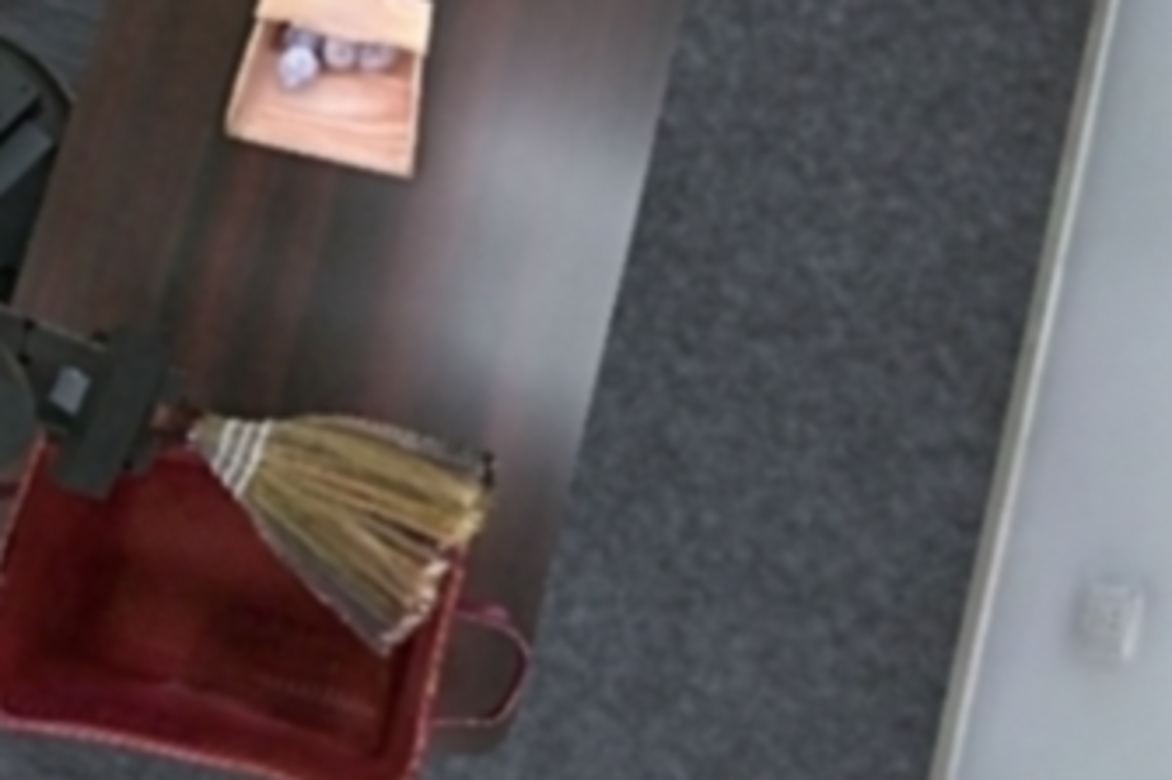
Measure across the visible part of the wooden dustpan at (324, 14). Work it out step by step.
Physical size ≈ 16.9 cm
Opposite edges: (263, 0), (426, 38)
Size in the image = √((426 - 263)² + (38 - 0)²) = 167 px
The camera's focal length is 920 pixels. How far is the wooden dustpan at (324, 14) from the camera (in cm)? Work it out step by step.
Depth = focal length · physical size / size in the image = 920 · 16.9 / 167 = 93.1 cm
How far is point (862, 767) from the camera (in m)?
1.63
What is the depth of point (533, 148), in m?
0.98
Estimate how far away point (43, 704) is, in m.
0.77
